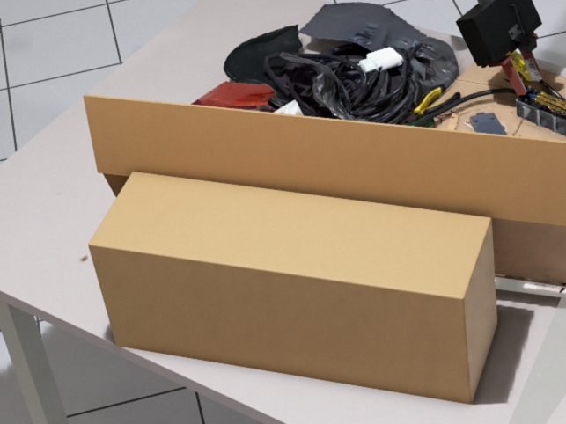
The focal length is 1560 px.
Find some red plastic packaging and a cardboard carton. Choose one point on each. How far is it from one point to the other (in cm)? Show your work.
Red plastic packaging: pixel (243, 98), depth ~ 272.2 cm
Cardboard carton: pixel (338, 311), depth ~ 218.8 cm
Offset in the image plane ~ 36.4 cm
Depth offset = 272.2 - 218.8 = 53.4 cm
Straight-line distance = sqrt(offset in the image plane**2 + depth offset**2) = sqrt(36.4**2 + 53.4**2) = 64.6 cm
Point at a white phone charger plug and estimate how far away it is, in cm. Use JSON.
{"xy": [390, 58], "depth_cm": 280.5}
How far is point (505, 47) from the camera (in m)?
2.626
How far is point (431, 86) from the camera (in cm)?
278.2
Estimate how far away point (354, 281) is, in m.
2.141
